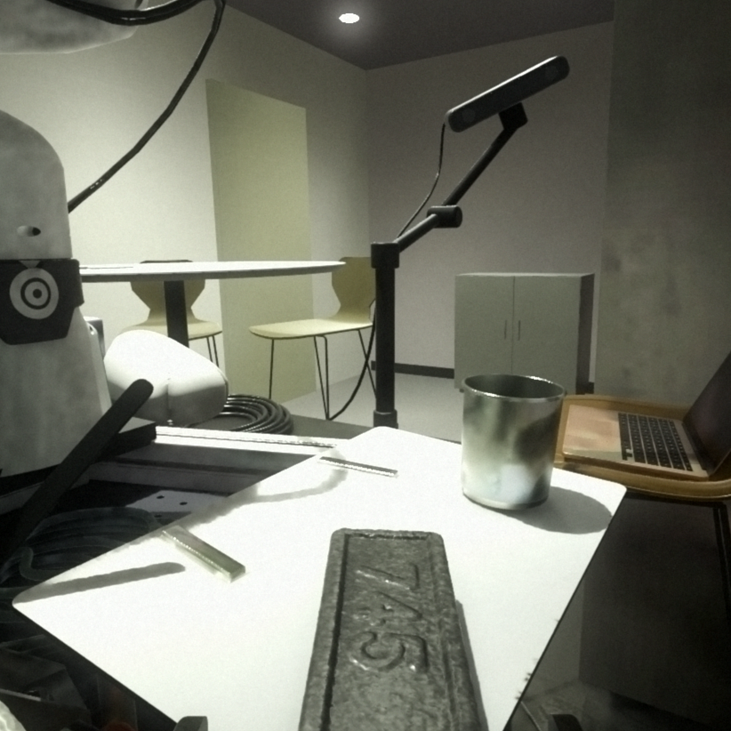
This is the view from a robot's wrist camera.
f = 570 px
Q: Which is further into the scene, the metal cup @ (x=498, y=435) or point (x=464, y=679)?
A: The metal cup @ (x=498, y=435)
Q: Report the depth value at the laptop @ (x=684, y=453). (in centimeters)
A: 95.1 centimeters
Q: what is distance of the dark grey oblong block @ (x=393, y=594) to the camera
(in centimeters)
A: 21.5 centimeters
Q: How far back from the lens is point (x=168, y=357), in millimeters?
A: 646 millimeters
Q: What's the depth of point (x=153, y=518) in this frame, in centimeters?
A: 36.8 centimeters
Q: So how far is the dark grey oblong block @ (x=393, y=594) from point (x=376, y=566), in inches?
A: 0.8 inches
